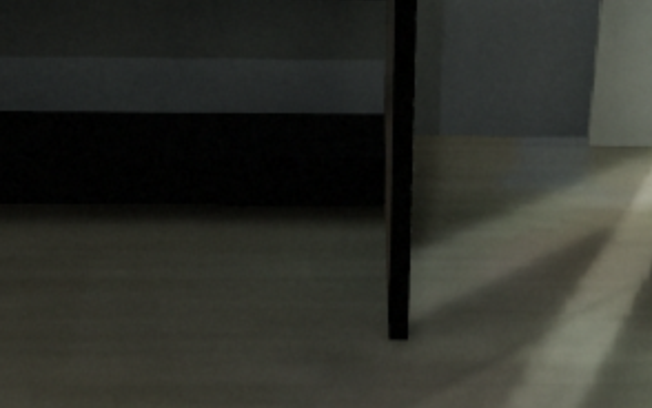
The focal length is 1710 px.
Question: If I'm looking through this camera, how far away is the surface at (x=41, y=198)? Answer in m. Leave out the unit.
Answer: 1.68

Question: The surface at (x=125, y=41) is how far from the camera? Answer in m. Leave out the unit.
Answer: 1.75

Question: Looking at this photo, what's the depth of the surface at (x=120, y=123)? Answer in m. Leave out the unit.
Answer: 1.69

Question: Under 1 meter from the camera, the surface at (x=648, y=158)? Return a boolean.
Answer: False

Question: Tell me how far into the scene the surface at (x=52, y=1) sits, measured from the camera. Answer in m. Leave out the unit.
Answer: 1.73

